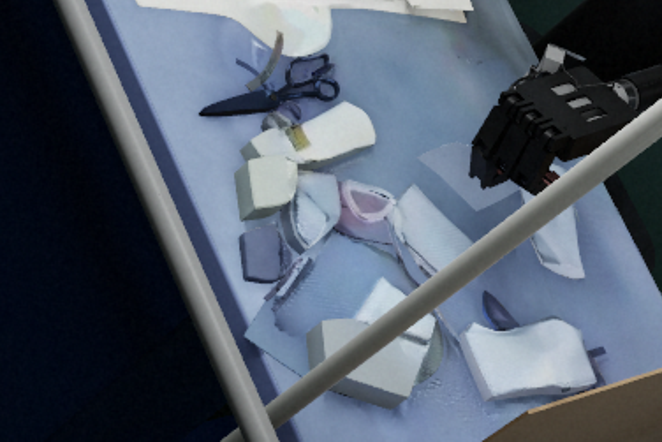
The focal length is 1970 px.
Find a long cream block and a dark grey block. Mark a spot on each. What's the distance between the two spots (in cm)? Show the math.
Long cream block: pixel (330, 139), depth ≈ 247.1 cm
Dark grey block: pixel (259, 243), depth ≈ 231.1 cm
Gap across the image ≈ 14.0 cm
Depth gap = 247.1 - 231.1 = 16.0 cm
Straight-line distance = √(gap across the image² + depth gap²) = √(14.0² + 16.0²) = 21.3 cm
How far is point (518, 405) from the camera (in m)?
2.458
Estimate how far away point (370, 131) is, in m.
2.536
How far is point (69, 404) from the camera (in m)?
2.606
